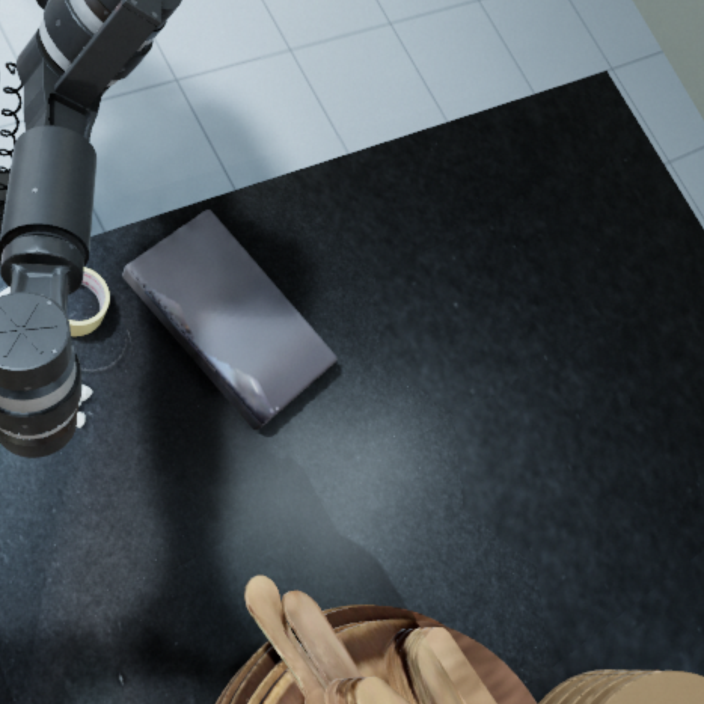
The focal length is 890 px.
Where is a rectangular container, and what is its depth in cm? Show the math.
Location: (208, 287)
Edges: (163, 239), (296, 395)
Apparent size = sqrt((296 - 163)**2 + (395 - 239)**2) = 205 px
Physical size ~ 31.4 cm
Distance = focal length * physical size / apparent size = 890 * 31.4 / 205 = 136.3 cm
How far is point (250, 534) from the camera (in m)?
1.311
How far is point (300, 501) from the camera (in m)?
1.354
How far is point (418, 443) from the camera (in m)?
1.457
